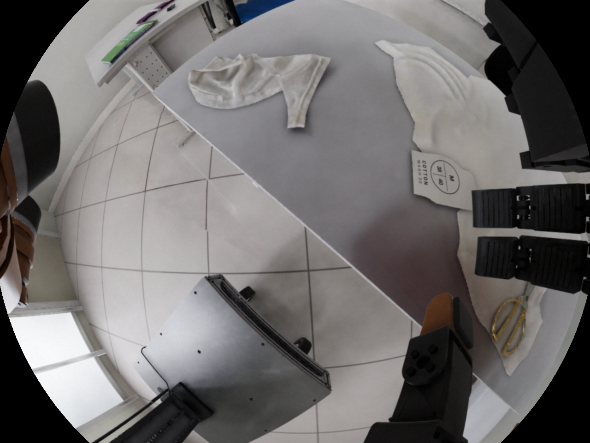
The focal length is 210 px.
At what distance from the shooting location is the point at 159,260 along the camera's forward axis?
1019mm

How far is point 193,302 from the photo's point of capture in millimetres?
560

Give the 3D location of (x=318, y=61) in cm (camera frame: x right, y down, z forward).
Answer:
(3.9, -26.5, 27.2)

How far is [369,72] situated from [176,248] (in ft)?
3.790

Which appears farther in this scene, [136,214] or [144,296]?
[136,214]

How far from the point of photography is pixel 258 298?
94.1 cm

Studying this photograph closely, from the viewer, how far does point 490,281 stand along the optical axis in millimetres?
209

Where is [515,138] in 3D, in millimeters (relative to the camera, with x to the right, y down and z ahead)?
(483, -182, 242)

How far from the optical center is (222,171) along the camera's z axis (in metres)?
1.075

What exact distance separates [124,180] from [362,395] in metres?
2.065

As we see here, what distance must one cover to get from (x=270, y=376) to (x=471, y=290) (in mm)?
569

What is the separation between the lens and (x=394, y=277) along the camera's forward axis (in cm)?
23.2

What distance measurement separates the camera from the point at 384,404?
0.767m

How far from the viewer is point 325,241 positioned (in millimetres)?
248

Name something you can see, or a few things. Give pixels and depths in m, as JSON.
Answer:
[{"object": "gold handled scissors", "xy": [510, 316], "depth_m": 0.184}]

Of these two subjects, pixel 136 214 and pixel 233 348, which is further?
pixel 136 214

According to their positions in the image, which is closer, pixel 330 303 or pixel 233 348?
pixel 233 348

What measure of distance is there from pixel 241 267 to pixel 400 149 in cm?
88.7
